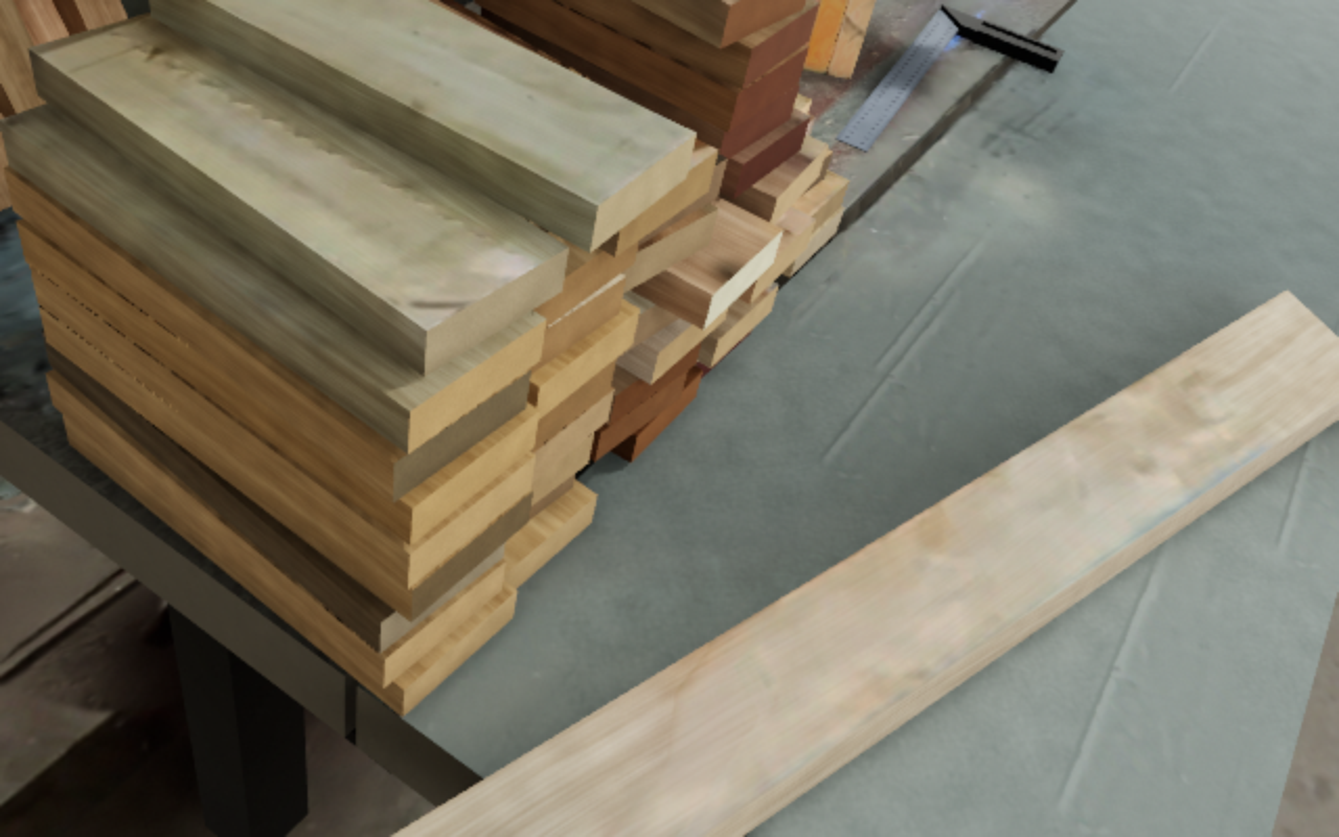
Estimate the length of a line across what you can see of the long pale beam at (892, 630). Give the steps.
Physical size ≈ 8.8 cm
Edge pixels: (847, 557), (935, 701)
Apparent size = sqrt((935 - 847)^2 + (701 - 557)^2) = 169 px
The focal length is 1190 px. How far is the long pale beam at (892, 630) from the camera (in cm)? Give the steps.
Depth = focal length * physical size / apparent size = 1190 * 8.8 / 169 = 62.0 cm
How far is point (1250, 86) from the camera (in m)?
1.292
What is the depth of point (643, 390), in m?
0.679
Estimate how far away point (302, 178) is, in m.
0.499
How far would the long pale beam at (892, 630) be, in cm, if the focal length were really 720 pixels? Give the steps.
Depth = focal length * physical size / apparent size = 720 * 8.8 / 169 = 37.5 cm
